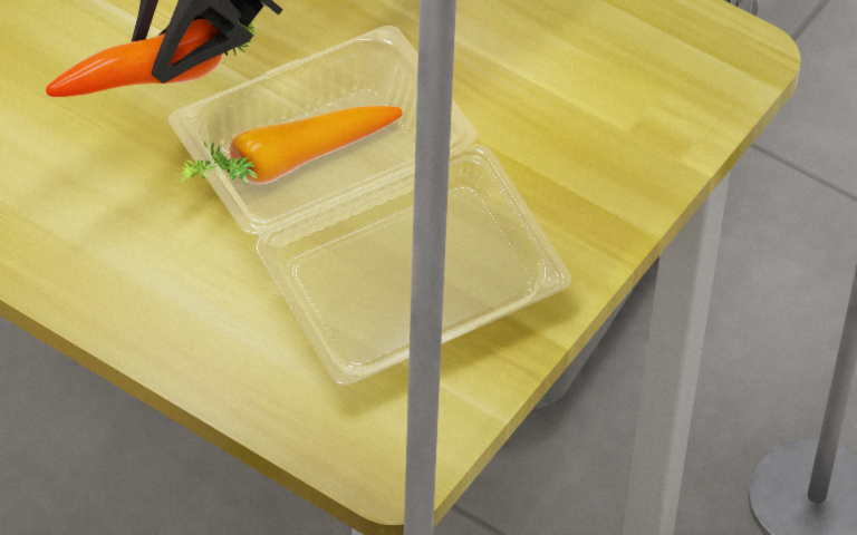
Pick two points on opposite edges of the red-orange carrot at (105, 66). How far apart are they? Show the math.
Physical span ≈ 3.0 cm
Endpoints: (103, 50), (109, 89)
Span in the image = √((109 − 103)² + (89 − 50)²) = 39 px
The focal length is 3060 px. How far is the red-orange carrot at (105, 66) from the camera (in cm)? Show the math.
Distance from the camera = focal length × physical span ÷ span in the image = 3060 × 3.0 ÷ 39 = 235.4 cm
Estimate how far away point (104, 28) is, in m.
2.55
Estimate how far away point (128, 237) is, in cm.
241.3
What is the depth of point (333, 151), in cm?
245.8
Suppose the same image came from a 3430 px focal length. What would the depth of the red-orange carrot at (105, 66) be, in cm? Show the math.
Distance from the camera = focal length × physical span ÷ span in the image = 3430 × 3.0 ÷ 39 = 263.8 cm
